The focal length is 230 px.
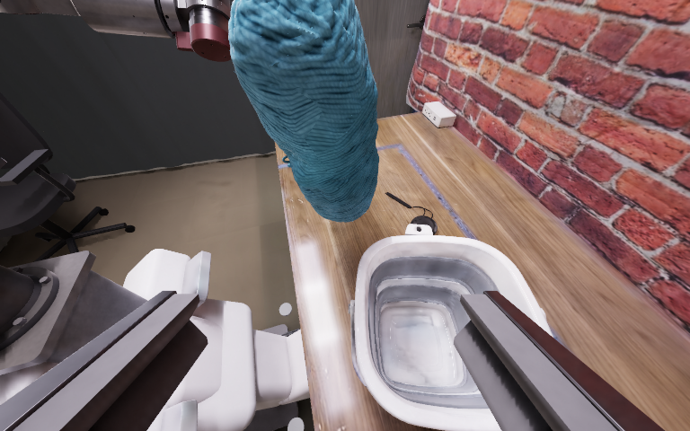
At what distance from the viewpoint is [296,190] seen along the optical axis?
748 millimetres

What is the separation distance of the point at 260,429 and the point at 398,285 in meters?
1.062

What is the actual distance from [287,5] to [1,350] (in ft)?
1.745

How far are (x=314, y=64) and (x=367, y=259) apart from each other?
0.271m

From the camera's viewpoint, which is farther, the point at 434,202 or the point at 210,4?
the point at 434,202

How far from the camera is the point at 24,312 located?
318 millimetres

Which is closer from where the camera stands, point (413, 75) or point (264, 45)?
point (264, 45)

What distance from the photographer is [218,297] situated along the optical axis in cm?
141.6

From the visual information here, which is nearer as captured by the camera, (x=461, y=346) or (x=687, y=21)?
(x=461, y=346)

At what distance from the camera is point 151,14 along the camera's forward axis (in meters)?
0.411

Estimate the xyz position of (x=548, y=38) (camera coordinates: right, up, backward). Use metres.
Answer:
(0.519, 0.453, -0.593)

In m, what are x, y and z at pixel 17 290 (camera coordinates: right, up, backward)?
(-0.445, -0.102, -0.316)

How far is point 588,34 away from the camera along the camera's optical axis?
513mm

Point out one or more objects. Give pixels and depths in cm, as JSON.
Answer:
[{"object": "white power strip", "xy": [446, 118], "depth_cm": 93.5}, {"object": "teal yarn", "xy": [326, 80], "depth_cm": 15.5}]

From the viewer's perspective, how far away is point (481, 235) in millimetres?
618

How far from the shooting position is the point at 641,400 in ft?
1.297

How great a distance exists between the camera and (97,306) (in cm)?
39.8

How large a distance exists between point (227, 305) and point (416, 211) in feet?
2.018
